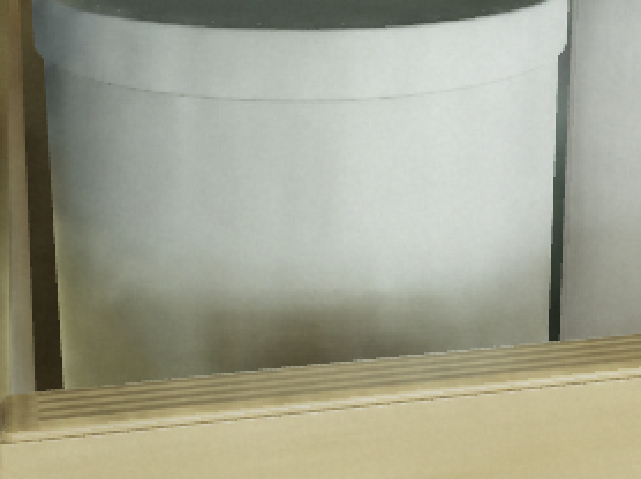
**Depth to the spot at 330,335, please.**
18.4 cm

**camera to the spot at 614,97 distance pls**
21.1 cm

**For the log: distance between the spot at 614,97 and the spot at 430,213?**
4.2 cm

